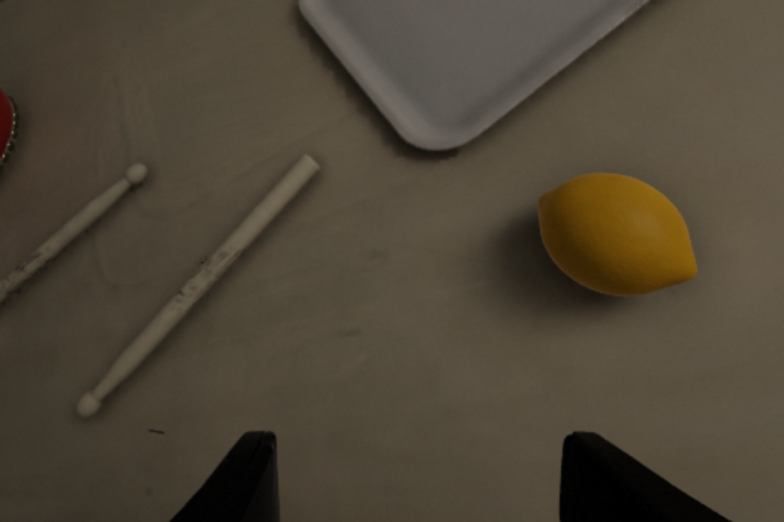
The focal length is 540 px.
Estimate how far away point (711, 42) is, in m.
0.274
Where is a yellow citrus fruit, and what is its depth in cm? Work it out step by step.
Position in the image: (593, 211)
Edge pixels: (599, 173), (630, 296)
Span in the image = √((630 − 599)² + (296 − 173)²) = 127 px
Actual span ≈ 5.3 cm
Distance = focal length × actual span ÷ span in the image = 540 × 5.3 ÷ 127 = 22.5 cm
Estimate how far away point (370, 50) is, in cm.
36.1
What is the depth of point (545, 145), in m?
0.291
